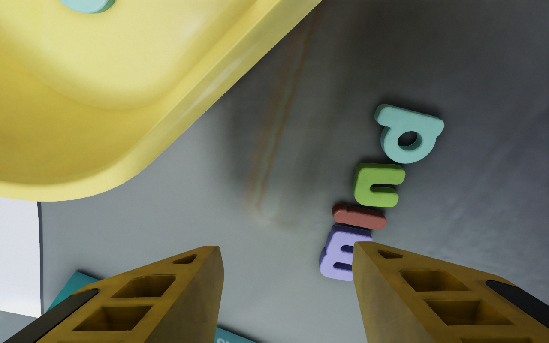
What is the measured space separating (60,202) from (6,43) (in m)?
0.083

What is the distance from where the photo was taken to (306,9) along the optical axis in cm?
6.1

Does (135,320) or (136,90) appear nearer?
(135,320)

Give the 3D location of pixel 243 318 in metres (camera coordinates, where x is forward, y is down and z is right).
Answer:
(0.206, 0.105, -0.022)

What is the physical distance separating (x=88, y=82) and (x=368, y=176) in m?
0.135

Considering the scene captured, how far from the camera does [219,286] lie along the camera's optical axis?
0.093 meters

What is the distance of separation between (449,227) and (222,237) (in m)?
0.131

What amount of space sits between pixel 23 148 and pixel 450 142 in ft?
0.572

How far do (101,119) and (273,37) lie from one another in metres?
0.088

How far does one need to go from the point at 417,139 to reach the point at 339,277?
9.2cm

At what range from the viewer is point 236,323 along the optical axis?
8.20 inches

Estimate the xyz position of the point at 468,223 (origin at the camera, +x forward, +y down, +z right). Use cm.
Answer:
(16.4, 2.9, 11.0)

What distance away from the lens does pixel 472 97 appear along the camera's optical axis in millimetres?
131

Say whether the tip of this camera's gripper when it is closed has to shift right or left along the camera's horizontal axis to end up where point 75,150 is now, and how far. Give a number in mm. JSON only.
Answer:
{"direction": "left", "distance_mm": 71}

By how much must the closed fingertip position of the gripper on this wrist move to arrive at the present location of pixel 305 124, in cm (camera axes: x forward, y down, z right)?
(4.3, -5.0, 1.1)

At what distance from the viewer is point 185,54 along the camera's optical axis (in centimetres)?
12.1

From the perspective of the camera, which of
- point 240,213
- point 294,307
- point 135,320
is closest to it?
point 135,320

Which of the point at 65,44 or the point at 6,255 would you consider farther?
the point at 6,255

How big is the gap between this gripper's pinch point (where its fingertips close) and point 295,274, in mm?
98

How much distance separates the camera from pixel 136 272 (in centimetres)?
7.4

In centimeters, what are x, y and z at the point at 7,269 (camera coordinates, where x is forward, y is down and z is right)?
(18.3, 6.2, -16.8)

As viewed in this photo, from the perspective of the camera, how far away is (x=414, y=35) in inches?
4.71

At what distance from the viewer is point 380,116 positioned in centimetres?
12.8

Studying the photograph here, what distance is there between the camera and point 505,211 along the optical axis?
160 mm

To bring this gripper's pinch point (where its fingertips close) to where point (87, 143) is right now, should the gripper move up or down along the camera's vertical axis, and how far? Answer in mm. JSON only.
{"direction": "up", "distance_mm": 38}

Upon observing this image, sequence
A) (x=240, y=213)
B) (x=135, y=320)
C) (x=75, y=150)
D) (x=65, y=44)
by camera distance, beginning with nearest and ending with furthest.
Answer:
1. (x=135, y=320)
2. (x=75, y=150)
3. (x=65, y=44)
4. (x=240, y=213)
